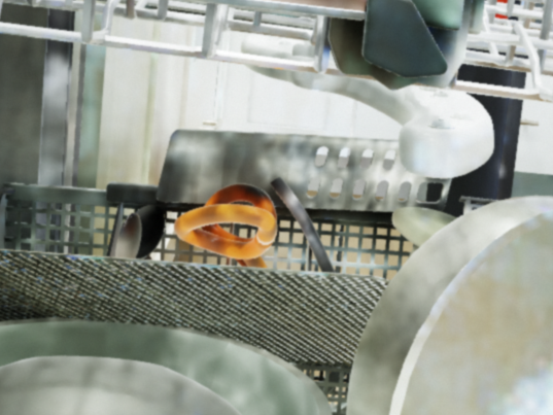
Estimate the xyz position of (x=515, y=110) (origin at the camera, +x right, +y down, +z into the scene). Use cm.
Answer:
(24.1, -9.8, 114.2)

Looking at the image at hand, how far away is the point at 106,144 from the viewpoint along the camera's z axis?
101.1 cm

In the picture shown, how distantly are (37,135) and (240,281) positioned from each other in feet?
1.024

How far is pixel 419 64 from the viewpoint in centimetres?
38.4

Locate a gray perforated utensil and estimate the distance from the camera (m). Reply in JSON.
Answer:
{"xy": [278, 154], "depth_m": 0.901}

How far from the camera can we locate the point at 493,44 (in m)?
0.554

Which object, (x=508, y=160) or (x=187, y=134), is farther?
(x=508, y=160)

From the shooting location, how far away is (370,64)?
0.403m

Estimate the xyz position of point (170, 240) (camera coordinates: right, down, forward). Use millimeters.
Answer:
(-153, 47, 1715)

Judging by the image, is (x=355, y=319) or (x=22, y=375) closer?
(x=22, y=375)

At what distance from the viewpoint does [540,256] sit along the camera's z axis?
77.3 centimetres

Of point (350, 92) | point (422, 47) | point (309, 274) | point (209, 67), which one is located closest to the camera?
point (422, 47)

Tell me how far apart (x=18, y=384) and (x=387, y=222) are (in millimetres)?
384

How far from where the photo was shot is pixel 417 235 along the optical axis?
2.696 feet

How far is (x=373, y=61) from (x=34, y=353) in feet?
1.576

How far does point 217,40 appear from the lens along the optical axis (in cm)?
44.8

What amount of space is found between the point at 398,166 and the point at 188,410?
346 millimetres

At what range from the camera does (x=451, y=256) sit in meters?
0.659
